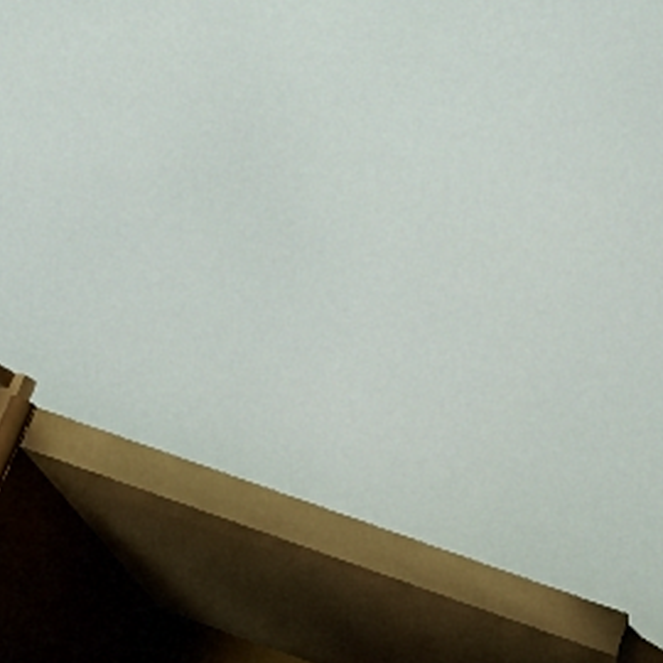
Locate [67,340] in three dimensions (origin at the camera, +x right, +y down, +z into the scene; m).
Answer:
(-0.041, 0.001, 0.244)

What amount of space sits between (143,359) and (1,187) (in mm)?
38

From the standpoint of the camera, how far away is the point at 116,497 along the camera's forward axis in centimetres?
15.0

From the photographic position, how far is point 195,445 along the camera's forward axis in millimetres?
237

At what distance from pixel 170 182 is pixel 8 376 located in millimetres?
112

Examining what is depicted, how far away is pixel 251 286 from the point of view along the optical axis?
24.6 centimetres

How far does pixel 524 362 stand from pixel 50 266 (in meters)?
0.08

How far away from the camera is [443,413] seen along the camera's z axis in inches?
9.36

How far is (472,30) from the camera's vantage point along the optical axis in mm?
260

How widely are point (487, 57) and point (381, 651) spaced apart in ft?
0.37

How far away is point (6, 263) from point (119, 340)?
0.89 inches

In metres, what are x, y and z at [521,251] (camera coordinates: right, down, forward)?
(0.030, -0.013, 0.246)

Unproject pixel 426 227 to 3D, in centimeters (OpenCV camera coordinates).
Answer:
(1.5, -1.7, 24.8)

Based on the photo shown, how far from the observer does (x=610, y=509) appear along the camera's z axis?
232 millimetres

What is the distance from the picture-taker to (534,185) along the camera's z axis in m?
0.25

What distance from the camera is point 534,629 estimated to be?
0.448 ft

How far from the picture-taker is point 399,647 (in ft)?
0.58
